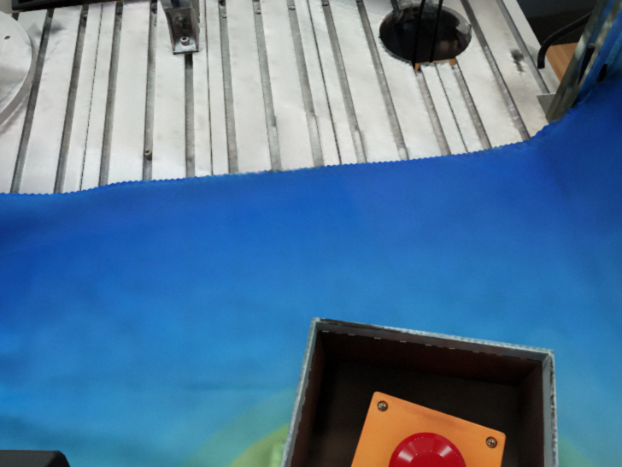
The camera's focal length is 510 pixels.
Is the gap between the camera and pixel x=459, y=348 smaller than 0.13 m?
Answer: Nope
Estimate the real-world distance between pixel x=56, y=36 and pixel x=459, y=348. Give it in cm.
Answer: About 56.8 cm, straight-line.
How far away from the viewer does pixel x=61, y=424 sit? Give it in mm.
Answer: It's 367 mm away.
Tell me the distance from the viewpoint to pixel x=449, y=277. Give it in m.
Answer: 0.398 m, roughly.
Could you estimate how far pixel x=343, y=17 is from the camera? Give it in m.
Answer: 0.593 m from the camera.
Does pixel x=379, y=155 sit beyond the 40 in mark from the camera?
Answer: Nope
